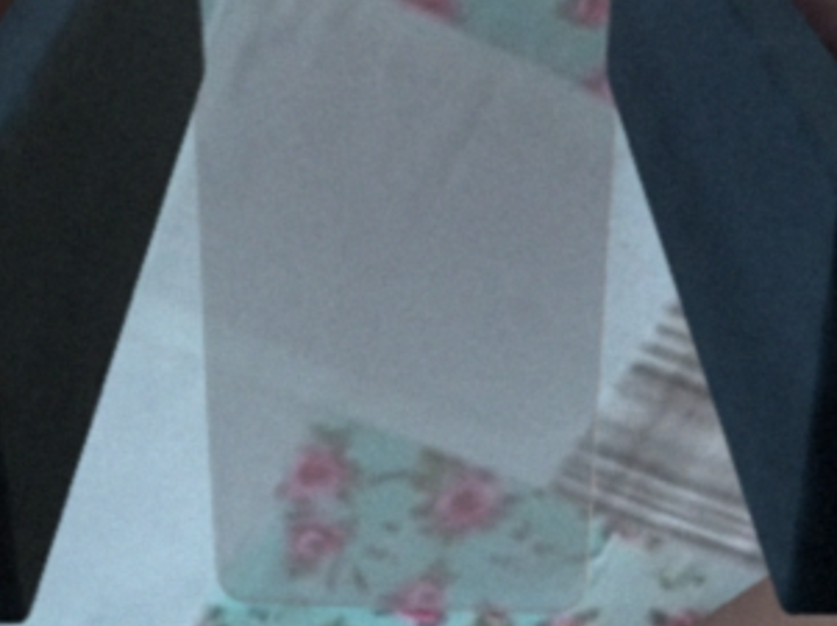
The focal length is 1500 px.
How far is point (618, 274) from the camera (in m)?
0.297
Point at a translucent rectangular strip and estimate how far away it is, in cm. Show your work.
Position in the image: (374, 123)
Endpoints: (200, 38), (608, 38)
Apparent size = 608 − 200 = 408 px
Real size ≈ 3.0 cm
Depth = focal length × real size ÷ apparent size = 1500 × 3.0 ÷ 408 = 11.0 cm
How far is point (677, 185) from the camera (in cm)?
8.3
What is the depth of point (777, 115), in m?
0.061
